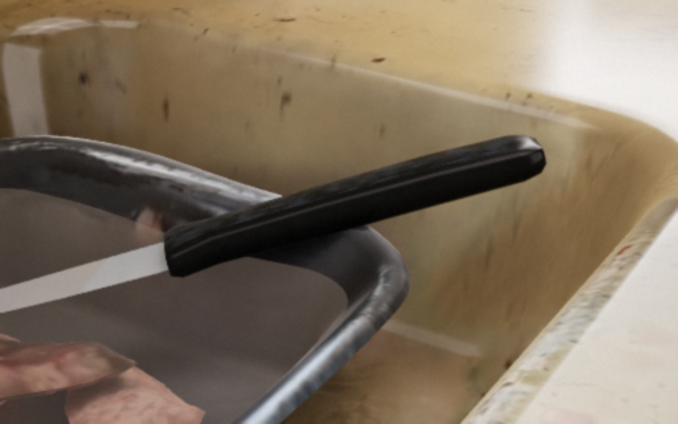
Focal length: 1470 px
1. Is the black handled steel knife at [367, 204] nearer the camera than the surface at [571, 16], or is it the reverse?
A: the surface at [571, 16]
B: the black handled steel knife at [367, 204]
B: the black handled steel knife at [367, 204]
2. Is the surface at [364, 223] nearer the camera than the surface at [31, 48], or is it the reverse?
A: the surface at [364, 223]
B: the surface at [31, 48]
A: the surface at [364, 223]
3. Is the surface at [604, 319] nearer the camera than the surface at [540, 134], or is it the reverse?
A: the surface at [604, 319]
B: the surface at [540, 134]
A: the surface at [604, 319]
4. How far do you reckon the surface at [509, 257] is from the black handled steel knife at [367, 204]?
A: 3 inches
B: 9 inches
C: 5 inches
A: 3 inches
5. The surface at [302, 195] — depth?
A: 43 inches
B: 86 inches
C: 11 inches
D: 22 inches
D: 22 inches
